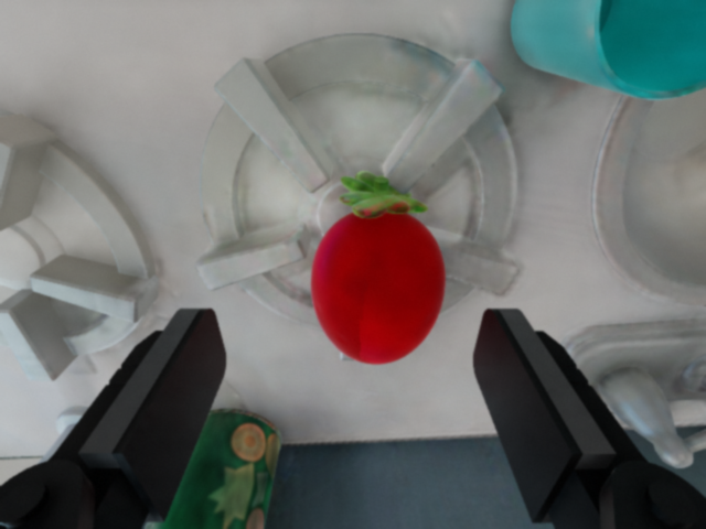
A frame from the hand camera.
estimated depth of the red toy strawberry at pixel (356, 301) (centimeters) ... 10.2
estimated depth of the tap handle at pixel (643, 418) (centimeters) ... 16.8
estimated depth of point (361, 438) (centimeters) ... 23.7
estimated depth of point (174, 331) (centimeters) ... 7.4
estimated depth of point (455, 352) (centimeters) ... 19.4
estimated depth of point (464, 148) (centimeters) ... 13.6
